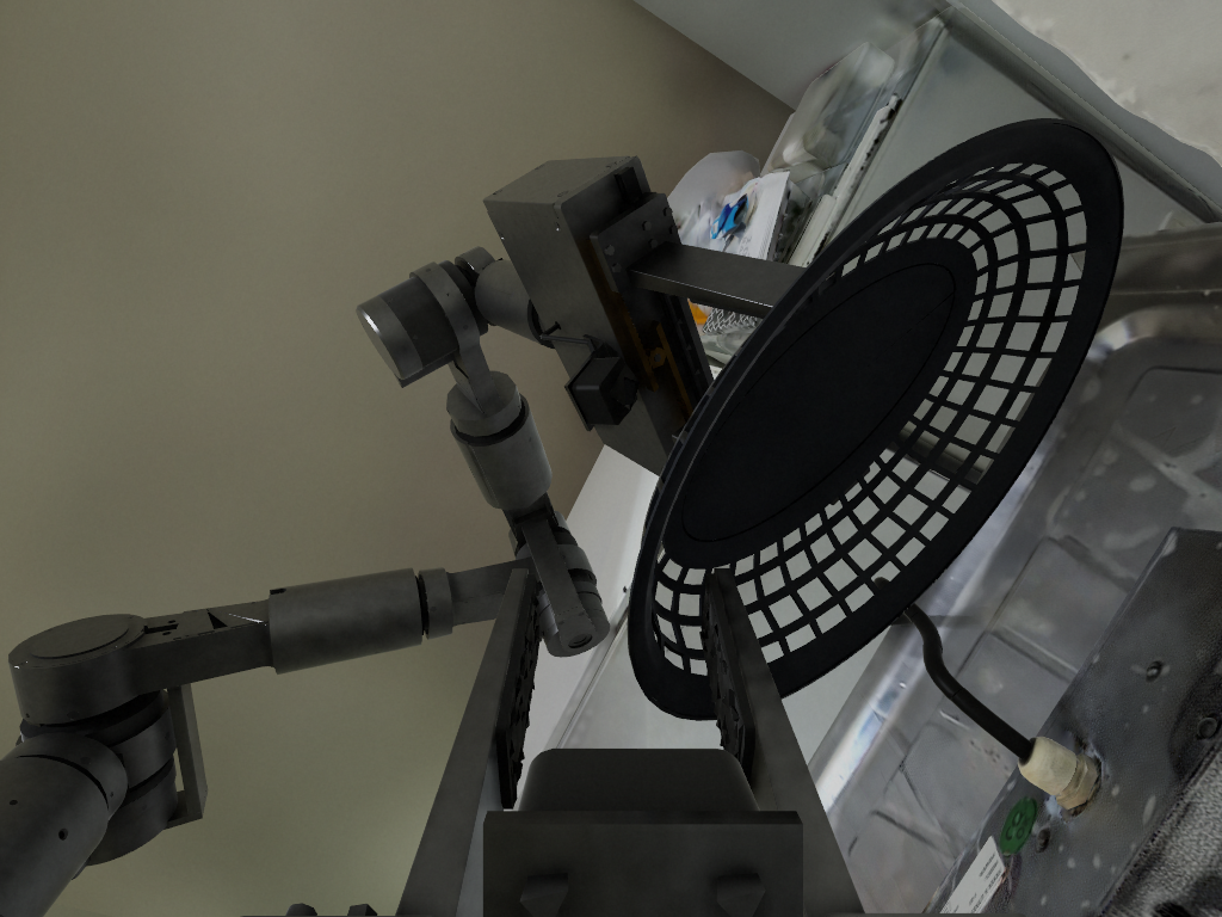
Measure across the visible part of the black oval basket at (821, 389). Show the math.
Physical span ≈ 23.2 cm
Opposite edges: (645, 695), (1105, 144)
Span in pixels = √((1105 − 645)² + (695 − 144)²) = 718 px
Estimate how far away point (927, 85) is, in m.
1.045
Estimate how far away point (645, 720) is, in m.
1.156
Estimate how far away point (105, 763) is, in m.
0.460
